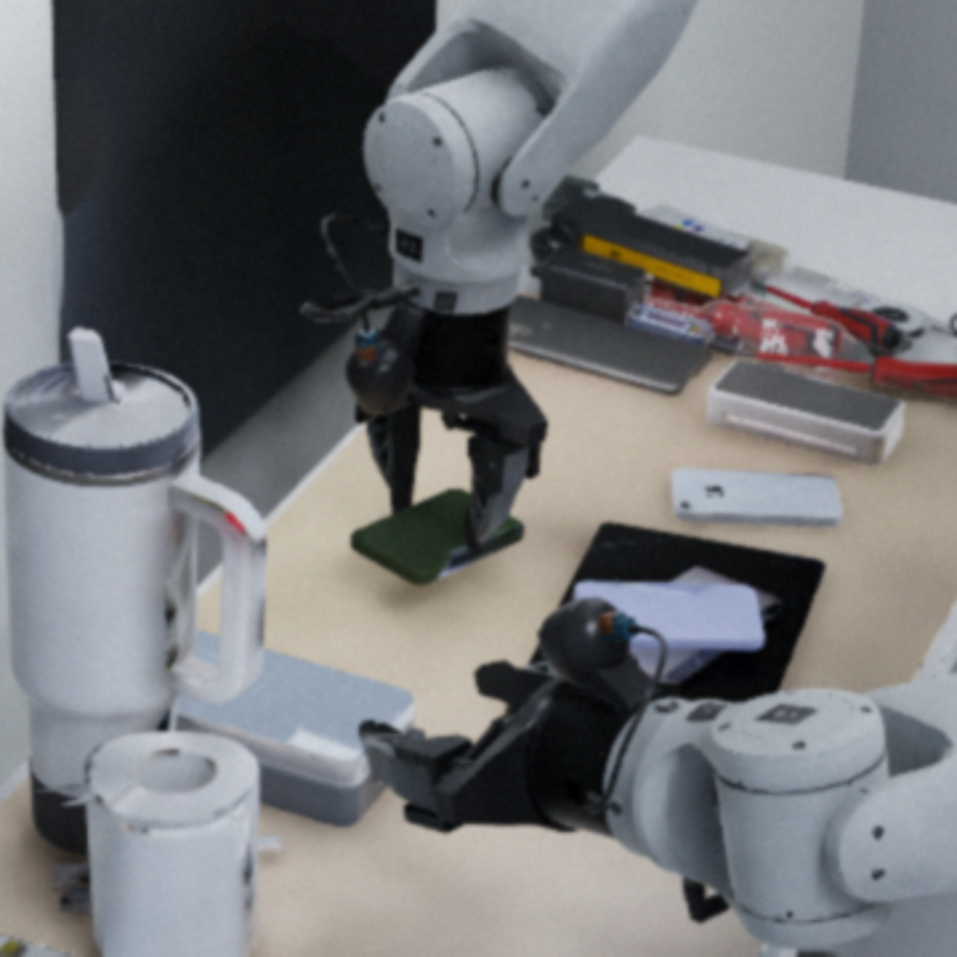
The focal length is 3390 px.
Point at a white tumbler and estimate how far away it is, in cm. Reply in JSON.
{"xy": [67, 535], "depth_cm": 173.6}
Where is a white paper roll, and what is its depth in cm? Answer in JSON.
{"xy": [176, 854], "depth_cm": 171.4}
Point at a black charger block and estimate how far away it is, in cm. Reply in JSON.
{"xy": [626, 288], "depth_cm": 245.9}
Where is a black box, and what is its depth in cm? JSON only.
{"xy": [695, 253], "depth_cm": 248.5}
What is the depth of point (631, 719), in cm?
155.5
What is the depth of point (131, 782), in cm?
173.6
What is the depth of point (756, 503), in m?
2.251
